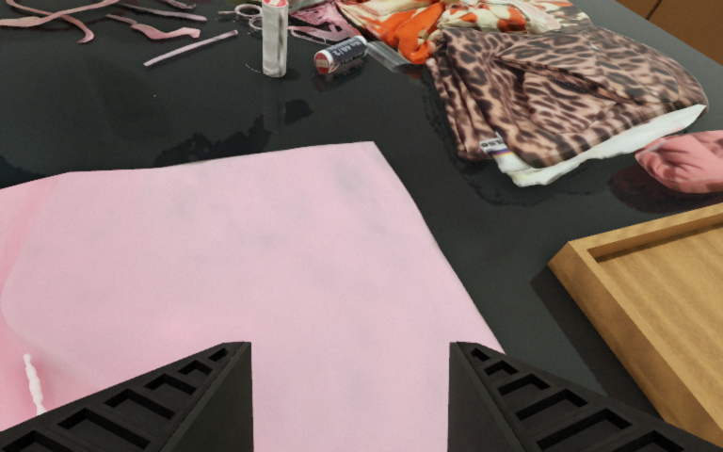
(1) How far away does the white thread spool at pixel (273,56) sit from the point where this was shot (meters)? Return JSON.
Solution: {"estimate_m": 0.336}
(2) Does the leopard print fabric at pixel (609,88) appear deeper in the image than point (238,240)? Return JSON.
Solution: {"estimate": true}
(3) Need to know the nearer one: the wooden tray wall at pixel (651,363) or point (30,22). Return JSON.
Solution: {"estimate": "wooden tray wall at pixel (651,363)"}
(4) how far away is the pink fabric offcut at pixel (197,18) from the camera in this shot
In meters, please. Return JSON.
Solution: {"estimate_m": 0.388}
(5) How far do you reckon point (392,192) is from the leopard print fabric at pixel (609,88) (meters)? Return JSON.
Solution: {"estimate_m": 0.219}
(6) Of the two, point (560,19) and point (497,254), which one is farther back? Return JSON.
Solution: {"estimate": "point (560,19)"}
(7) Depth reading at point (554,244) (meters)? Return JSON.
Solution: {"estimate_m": 0.280}
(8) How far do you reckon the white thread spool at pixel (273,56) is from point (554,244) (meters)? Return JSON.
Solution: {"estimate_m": 0.268}
